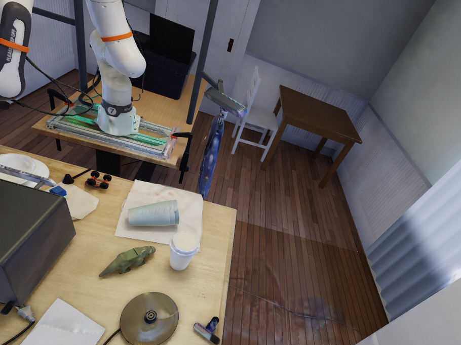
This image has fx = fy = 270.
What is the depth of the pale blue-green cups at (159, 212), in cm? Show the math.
True size ≈ 15.8 cm
Endpoints: (128, 216), (178, 211)
Size in pixels = sqrt((178 - 128)^2 + (216 - 211)^2) = 50 px
Distance = focal length * true size / size in pixels = 270 * 15.8 / 50 = 85.3 cm
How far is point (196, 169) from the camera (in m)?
2.693
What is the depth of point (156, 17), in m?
1.440
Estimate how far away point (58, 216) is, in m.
0.662
